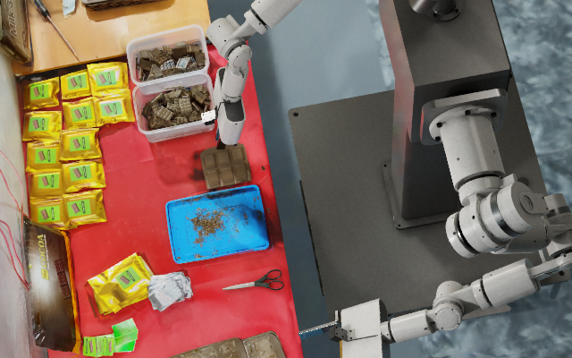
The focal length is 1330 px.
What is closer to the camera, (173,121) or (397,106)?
(397,106)

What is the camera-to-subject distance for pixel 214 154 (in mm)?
3214

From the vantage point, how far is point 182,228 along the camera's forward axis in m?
3.145

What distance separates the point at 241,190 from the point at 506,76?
0.964 meters

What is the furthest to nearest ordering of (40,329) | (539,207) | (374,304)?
(40,329), (374,304), (539,207)

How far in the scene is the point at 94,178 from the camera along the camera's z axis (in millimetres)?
3195

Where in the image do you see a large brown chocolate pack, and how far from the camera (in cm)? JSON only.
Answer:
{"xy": [46, 270], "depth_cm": 301.3}

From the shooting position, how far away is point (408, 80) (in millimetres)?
2416

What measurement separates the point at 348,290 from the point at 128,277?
0.512 meters

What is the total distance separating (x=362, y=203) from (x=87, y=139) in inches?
27.11

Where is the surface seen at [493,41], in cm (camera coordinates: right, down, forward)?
(37.3, -24.6, 238.2)

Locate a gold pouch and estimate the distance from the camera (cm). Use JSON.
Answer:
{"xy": [79, 149], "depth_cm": 322.8}

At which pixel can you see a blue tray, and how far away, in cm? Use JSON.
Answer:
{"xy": [239, 230], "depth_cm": 313.5}

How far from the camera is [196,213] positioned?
3.159 m

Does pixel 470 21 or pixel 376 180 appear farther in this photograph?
pixel 376 180

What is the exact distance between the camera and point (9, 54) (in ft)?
10.615

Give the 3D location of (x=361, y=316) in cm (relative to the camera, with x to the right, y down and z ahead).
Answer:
(15.6, 28.3, 274.0)

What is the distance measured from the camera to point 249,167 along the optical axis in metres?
3.195

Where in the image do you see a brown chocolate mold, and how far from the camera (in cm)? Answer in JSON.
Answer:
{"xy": [223, 171], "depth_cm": 319.0}

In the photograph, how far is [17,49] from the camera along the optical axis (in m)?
3.257

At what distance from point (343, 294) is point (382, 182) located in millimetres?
302
